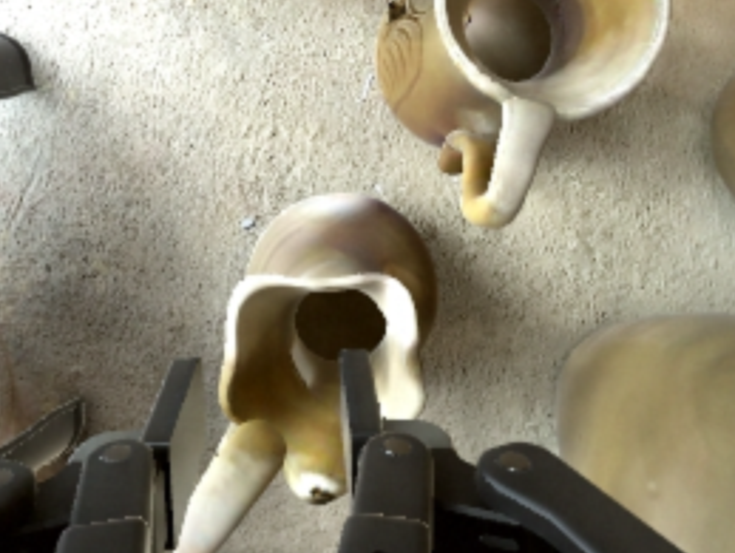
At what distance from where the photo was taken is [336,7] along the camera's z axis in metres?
0.56

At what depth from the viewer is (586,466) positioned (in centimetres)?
46.5

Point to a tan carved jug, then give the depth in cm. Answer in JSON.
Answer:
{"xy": [455, 49], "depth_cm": 34.4}

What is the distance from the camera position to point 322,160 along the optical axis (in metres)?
0.59

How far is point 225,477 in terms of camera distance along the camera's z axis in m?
0.35

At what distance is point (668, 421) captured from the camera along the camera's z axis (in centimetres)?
40.1

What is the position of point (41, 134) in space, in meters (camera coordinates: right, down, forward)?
(-0.316, -0.140, 0.571)

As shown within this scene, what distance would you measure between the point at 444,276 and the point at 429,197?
7.4 cm

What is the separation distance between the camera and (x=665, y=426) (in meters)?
0.40

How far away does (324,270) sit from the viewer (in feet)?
1.41

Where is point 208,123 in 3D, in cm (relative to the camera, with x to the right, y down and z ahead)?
(-15.4, -15.1, 57.8)

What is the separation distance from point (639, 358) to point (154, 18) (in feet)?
1.58

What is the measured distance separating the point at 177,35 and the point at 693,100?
0.48 metres

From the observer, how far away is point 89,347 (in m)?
0.62

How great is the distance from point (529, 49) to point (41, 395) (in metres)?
0.56
